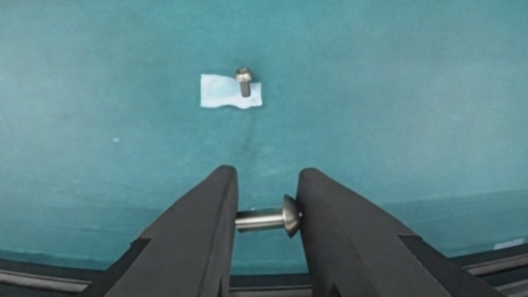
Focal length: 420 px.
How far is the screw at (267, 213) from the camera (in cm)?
8.5
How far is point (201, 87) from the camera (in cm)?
12.4
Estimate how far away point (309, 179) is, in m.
0.08
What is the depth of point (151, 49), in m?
0.12
